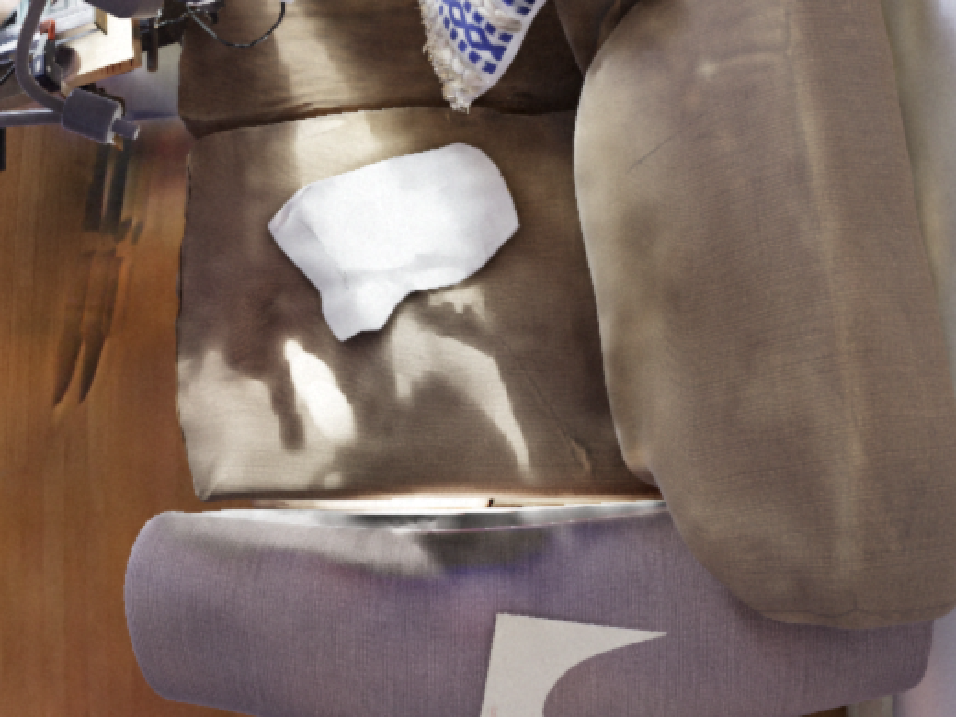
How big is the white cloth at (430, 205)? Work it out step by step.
True size ≈ 30.1 cm
Edge pixels: (307, 277), (497, 167)
Size in pixels = √((497 − 307)² + (277 − 167)²) = 220 px
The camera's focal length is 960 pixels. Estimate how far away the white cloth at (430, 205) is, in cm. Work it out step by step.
Depth = focal length × true size / size in pixels = 960 × 30.1 / 220 = 131.3 cm
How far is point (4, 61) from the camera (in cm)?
125.2
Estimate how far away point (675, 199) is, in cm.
93.5
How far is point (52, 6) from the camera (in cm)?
122.4
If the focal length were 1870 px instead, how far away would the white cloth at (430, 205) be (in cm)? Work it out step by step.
Depth = focal length × true size / size in pixels = 1870 × 30.1 / 220 = 255.8 cm
